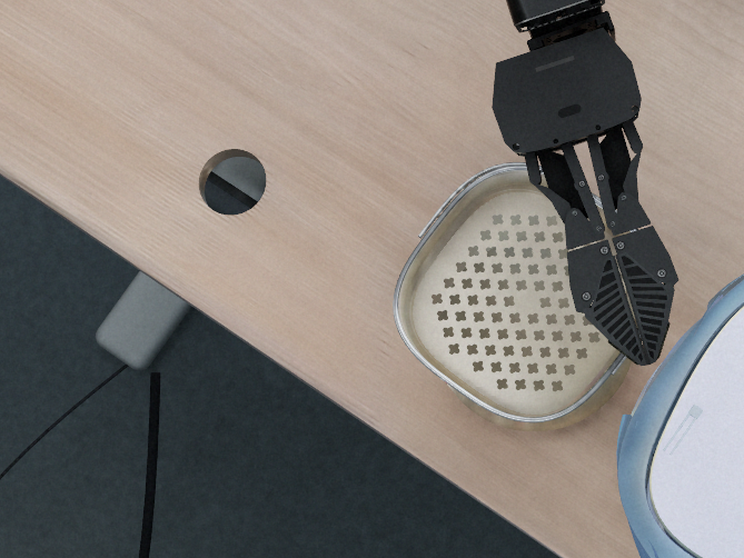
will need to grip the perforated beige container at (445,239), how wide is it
11cm
